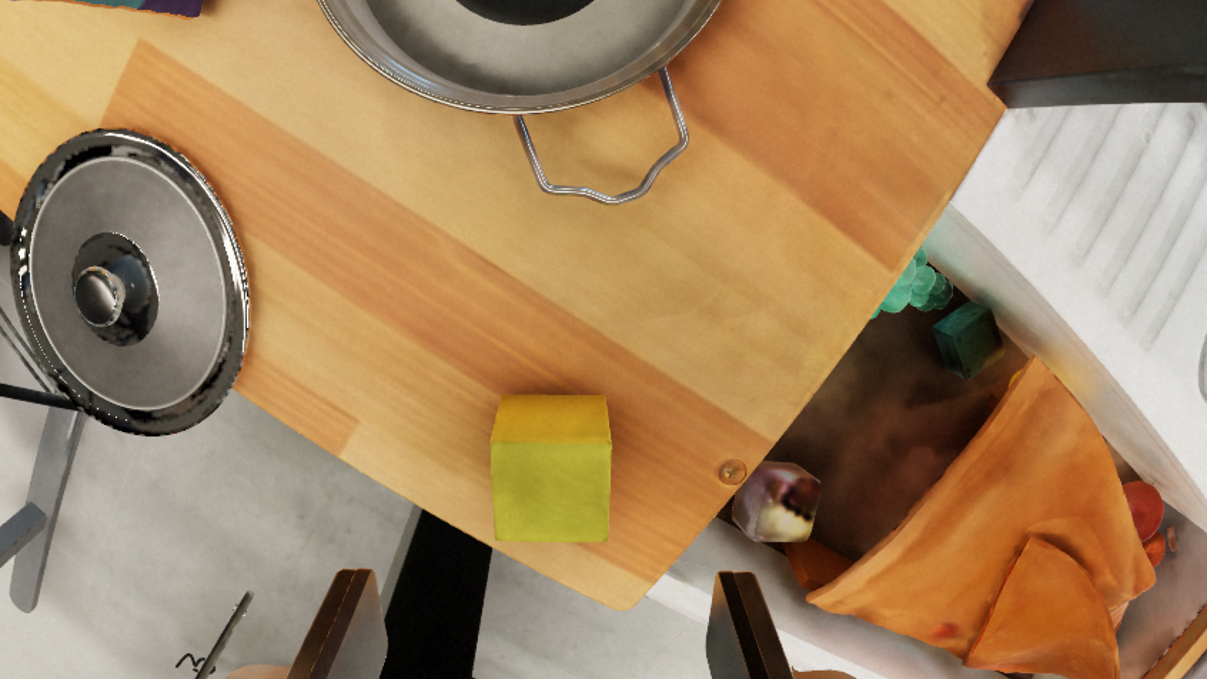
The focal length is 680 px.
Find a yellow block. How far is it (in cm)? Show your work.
Location: (569, 478)
Edge pixels: (490, 468), (610, 468)
Size in the image = 610 − 490 = 120 px
Physical size ≈ 2.9 cm
Distance from the camera = focal length × physical size ÷ size in the image = 680 × 2.9 ÷ 120 = 16.4 cm
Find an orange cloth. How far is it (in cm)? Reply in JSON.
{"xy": [987, 579], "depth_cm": 23.9}
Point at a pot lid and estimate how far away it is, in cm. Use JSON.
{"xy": [127, 253], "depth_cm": 17.4}
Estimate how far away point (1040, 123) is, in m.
0.168
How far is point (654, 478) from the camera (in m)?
0.195
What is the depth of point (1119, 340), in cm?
18.4
